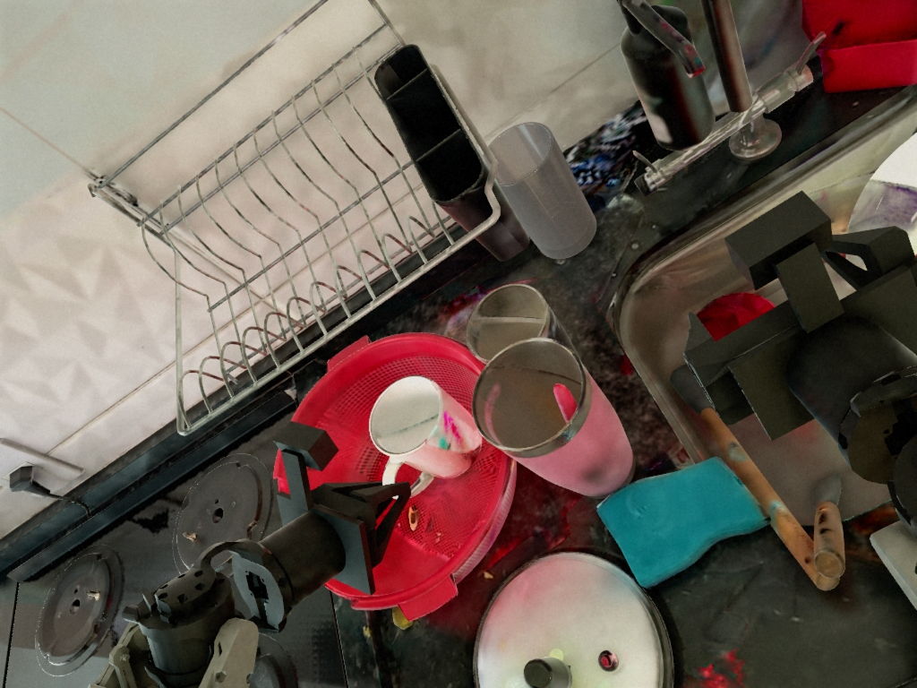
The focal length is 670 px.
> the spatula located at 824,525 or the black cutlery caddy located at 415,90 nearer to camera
the spatula
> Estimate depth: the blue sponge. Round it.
about 54cm
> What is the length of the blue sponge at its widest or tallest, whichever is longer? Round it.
about 11cm
